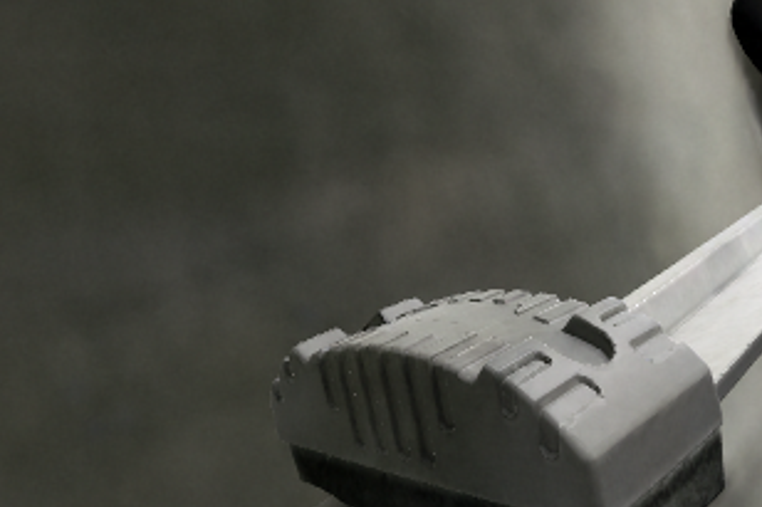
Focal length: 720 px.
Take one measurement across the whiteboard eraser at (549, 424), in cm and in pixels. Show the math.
Physical size ≈ 13.0 cm
Opposite edges: (297, 345), (724, 479)
Size in pixels = sqrt((724 - 297)^2 + (479 - 345)^2) = 448 px
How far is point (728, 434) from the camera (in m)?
1.111
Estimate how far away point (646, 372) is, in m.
0.171
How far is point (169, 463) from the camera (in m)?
0.488
